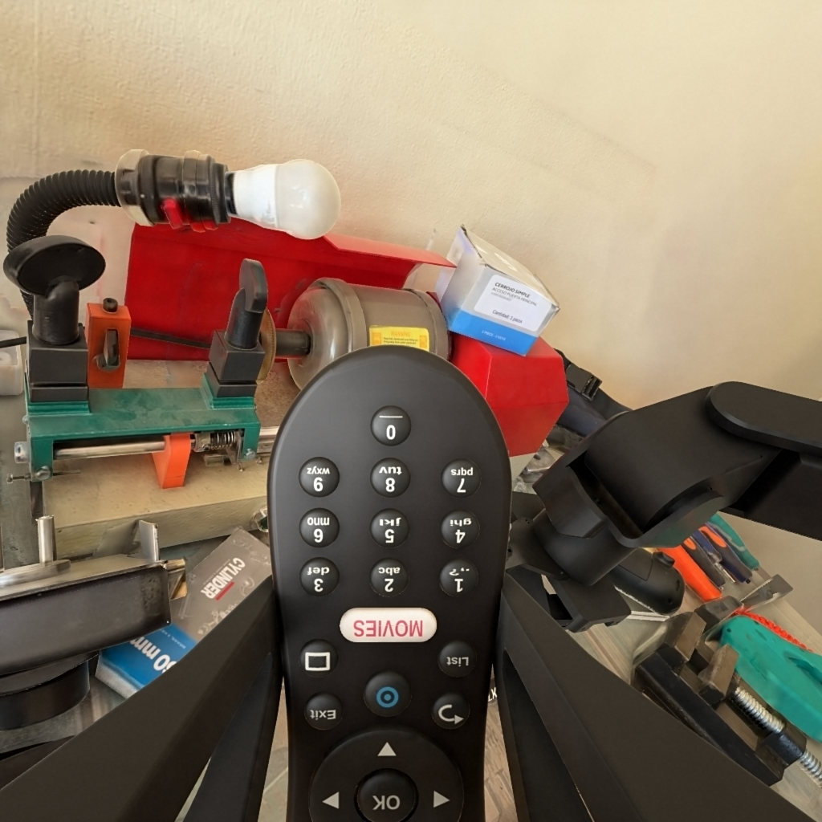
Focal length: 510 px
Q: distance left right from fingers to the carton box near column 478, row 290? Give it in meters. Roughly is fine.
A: For the carton box near column 478, row 290: 0.07m right.
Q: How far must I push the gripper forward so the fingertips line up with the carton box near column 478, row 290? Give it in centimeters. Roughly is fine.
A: About 37cm.
